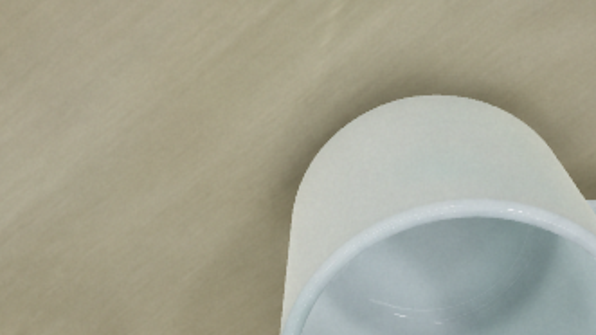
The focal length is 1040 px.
<question>Looking at this photo, what's the depth of the spot at pixel column 526, row 175?</question>
<answer>215 mm</answer>
<question>At what distance from the camera does the spot at pixel column 373, row 229 appear?</question>
<answer>198 mm</answer>
<question>Report the depth value at the spot at pixel column 577, row 202.</question>
<answer>216 mm</answer>
<question>How far does the camera sit from the spot at pixel column 431, row 80?</question>
<answer>280 mm</answer>
<question>Taking depth into account, what's the distance between the spot at pixel column 373, row 229 and the spot at pixel column 431, row 80?</question>
<answer>92 mm</answer>
<question>How far from the camera would you say the spot at pixel column 375, row 290 is?</question>
<answer>295 mm</answer>
<question>Camera distance of the spot at pixel column 134, row 24?</question>
<answer>277 mm</answer>
